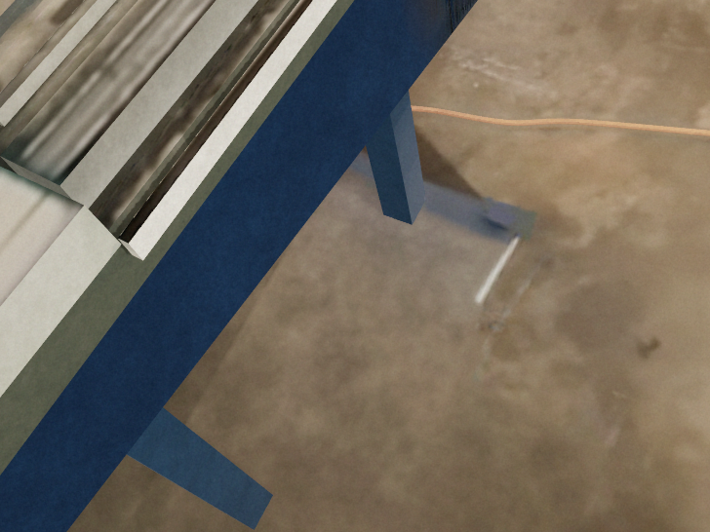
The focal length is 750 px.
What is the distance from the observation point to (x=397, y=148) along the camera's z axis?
99.3cm

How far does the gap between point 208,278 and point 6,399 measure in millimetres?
326

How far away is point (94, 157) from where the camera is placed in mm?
298

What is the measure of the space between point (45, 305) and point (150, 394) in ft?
1.175

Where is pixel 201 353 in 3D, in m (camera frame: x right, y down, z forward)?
(-0.131, 0.074, 0.634)

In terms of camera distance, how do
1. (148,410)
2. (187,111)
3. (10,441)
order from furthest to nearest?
(148,410) > (187,111) > (10,441)

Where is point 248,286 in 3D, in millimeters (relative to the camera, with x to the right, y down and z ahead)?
(-94, 18, 652)

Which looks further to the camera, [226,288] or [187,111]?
[226,288]

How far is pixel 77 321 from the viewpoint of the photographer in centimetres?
30.4

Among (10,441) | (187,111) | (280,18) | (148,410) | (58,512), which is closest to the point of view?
(10,441)

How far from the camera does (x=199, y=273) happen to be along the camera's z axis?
0.599 meters

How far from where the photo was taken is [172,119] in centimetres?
32.2

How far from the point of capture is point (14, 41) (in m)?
0.366

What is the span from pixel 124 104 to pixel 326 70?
0.352 m

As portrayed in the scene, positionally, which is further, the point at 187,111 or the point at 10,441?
the point at 187,111

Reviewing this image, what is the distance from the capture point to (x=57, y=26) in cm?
36.5

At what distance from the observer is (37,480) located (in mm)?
542

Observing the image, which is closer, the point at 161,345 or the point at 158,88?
the point at 158,88

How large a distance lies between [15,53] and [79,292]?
0.519 feet

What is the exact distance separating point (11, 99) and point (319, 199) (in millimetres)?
376

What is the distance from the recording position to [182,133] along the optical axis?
12.50 inches

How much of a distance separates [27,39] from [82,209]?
155 mm

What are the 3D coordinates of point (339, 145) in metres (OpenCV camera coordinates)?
(-0.014, -0.110, 0.684)
